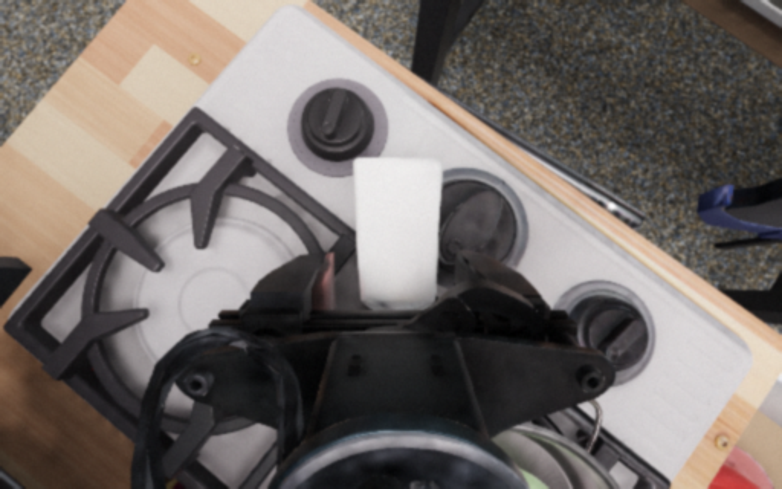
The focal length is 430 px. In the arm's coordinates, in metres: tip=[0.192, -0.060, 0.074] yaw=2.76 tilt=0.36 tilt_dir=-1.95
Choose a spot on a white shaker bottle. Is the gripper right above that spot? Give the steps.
White shaker bottle: at (403, 225)
Going straight down, the gripper lands at: (393, 281)
Offset right in the image ~ 0.004 m
Offset up in the image ~ 0.021 m
Image right, in the arm's axes = (cos(yaw), sin(yaw)) = (cos(2.76), sin(2.76)) = (-0.928, 0.372)
Image up, in the arm's axes = (-sin(yaw), cos(yaw)) = (-0.372, -0.928)
Move = offset right * image right + offset up * image up = 0.004 * (-0.928, 0.372) + 0.021 * (-0.372, -0.928) = (-0.012, -0.018) m
New position = tip + move = (0.192, -0.060) + (-0.012, -0.018) = (0.180, -0.078) m
Length of the move = sqrt((-0.012)**2 + (-0.018)**2) = 0.022 m
Lined up (within 0.02 m)? 0.022 >= 0.02, so no
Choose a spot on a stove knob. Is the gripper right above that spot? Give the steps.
Stove knob: at (335, 136)
Going straight down, the gripper lands at: (393, 281)
Offset right in the image ~ -0.026 m
Offset up in the image ~ 0.066 m
Image right, in the arm's axes = (cos(yaw), sin(yaw)) = (cos(2.76), sin(2.76)) = (-0.928, 0.372)
Image up, in the arm's axes = (-sin(yaw), cos(yaw)) = (-0.372, -0.928)
Move = offset right * image right + offset up * image up = -0.026 * (-0.928, 0.372) + 0.066 * (-0.372, -0.928) = (0.000, -0.071) m
New position = tip + move = (0.192, -0.060) + (0.000, -0.071) = (0.192, -0.131) m
Length of the move = sqrt(0.000**2 + (-0.071)**2) = 0.071 m
Lined up (within 0.02 m)? 0.071 >= 0.02, so no
